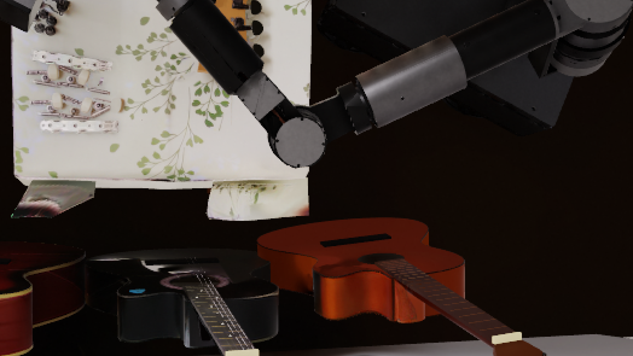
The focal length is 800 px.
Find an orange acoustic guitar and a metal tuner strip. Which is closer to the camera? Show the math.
Orange acoustic guitar: at (390, 262), depth ≈ 152.7 cm
Metal tuner strip: at (54, 58), depth ≈ 113.6 cm
Comparison: 113.6 < 152.7
Closer to the camera: metal tuner strip
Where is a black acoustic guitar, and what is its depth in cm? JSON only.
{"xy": [147, 281], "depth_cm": 150.0}
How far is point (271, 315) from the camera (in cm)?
143.5
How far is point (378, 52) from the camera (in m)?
1.696
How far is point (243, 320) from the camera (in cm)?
139.8
